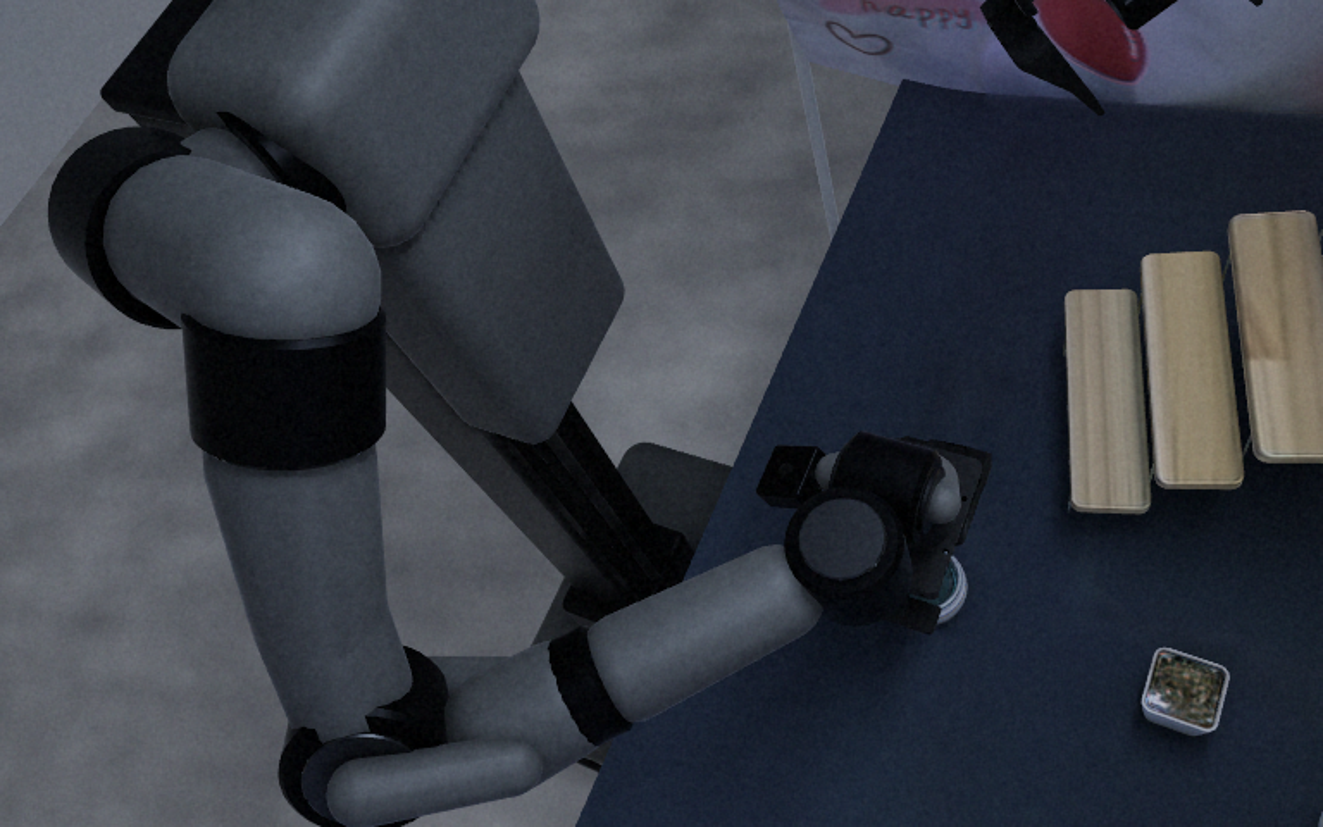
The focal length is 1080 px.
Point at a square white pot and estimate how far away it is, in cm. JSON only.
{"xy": [1179, 691], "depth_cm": 75.8}
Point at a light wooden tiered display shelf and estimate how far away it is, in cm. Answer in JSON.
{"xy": [1277, 321], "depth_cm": 74.8}
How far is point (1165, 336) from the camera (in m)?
0.81
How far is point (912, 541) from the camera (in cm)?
61.9
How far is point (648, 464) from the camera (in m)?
1.65
